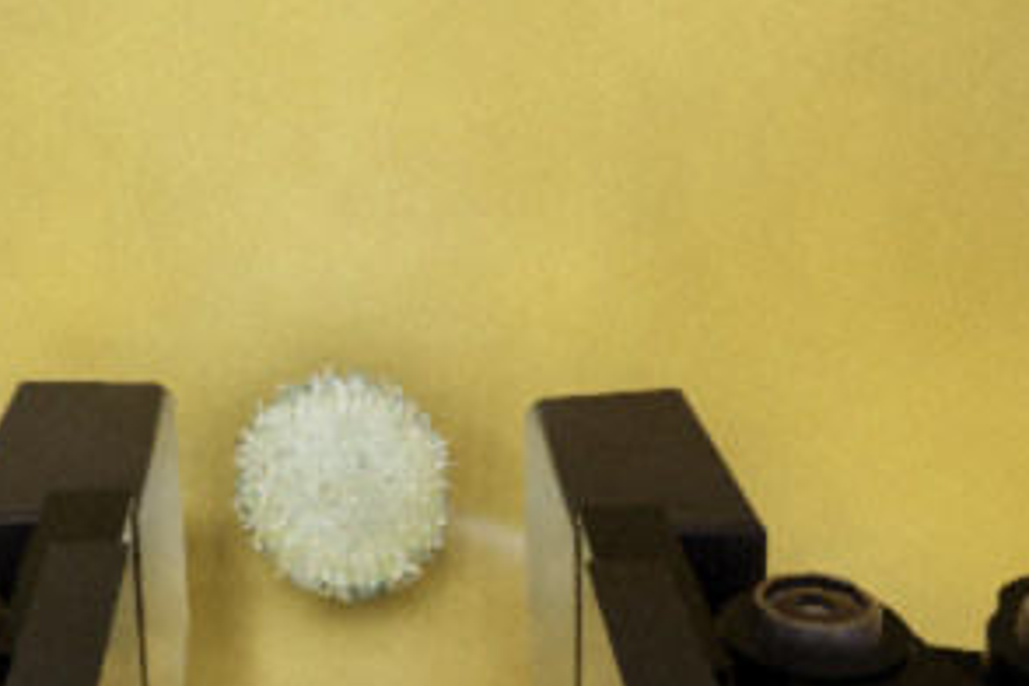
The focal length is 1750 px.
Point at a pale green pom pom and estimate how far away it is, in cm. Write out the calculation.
Position in the image: (341, 484)
Edge pixels: (276, 396), (416, 570)
Size in the image = sqrt((416 - 276)^2 + (570 - 396)^2) = 223 px
True size: about 1.4 cm
Depth = focal length * true size / size in the image = 1750 * 1.4 / 223 = 11.0 cm
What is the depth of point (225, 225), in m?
0.107
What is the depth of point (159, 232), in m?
0.106
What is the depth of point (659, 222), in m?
0.102
